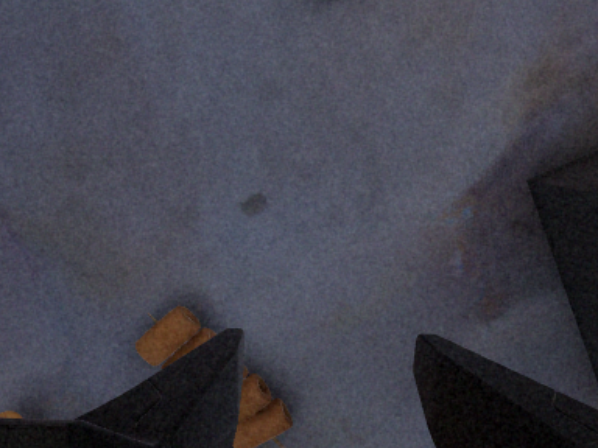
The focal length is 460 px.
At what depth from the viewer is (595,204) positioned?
207 mm

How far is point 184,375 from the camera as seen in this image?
0.07m

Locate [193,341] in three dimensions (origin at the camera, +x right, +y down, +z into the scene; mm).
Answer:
(-63, 70, 270)

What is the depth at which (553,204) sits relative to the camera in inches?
9.65

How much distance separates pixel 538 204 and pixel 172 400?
25.1 cm

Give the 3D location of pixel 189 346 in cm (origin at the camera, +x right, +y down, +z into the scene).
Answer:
(-6.6, 7.3, 27.0)

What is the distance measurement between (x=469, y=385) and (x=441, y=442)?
0.71 inches

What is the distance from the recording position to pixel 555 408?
0.07 metres

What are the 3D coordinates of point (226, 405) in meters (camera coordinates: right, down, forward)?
(-0.014, 0.034, 0.085)

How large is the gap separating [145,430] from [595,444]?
0.06m

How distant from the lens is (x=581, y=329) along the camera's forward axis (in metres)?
0.28

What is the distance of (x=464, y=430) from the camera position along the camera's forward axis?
83mm

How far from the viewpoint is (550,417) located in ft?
0.21

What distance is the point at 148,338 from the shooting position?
266 mm

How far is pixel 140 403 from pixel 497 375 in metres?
0.06

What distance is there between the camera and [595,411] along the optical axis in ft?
0.22
